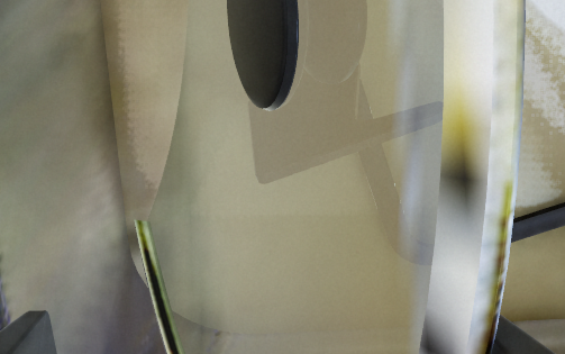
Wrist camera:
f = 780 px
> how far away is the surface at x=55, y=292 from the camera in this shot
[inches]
9 in
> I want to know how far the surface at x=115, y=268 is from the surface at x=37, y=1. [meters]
0.13 m
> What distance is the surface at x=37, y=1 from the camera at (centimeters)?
21 cm
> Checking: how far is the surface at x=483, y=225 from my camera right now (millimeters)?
88 mm
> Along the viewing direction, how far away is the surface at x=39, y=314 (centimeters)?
11 cm
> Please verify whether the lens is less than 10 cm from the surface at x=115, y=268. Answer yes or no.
No
